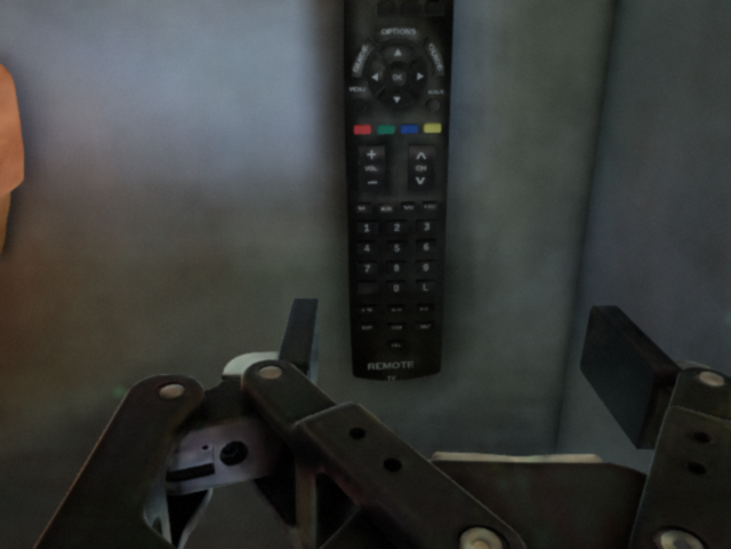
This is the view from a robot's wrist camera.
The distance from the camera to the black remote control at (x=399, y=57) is 10.1 inches.
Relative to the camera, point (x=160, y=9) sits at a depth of 10.6 inches.
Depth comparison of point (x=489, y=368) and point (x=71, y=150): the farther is point (x=489, y=368).
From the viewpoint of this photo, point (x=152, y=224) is 12.1 inches away.
